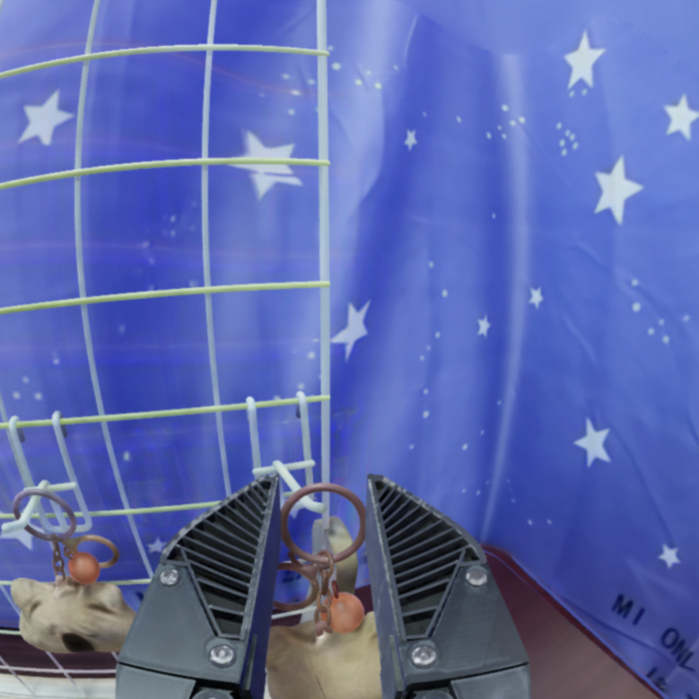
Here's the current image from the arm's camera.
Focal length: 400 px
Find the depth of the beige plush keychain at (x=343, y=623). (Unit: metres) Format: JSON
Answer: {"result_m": 0.110}
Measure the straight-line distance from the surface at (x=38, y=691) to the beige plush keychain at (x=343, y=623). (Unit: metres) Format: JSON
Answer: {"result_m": 0.307}
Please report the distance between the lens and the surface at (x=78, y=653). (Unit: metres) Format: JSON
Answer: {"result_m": 0.229}
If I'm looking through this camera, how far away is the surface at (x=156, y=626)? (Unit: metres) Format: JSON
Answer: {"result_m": 0.057}
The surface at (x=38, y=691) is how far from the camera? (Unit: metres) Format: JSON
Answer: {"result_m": 0.156}
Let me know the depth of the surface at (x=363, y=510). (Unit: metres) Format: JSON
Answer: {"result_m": 0.122}
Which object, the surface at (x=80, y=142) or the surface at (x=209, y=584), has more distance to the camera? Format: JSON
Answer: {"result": "surface at (x=80, y=142)"}
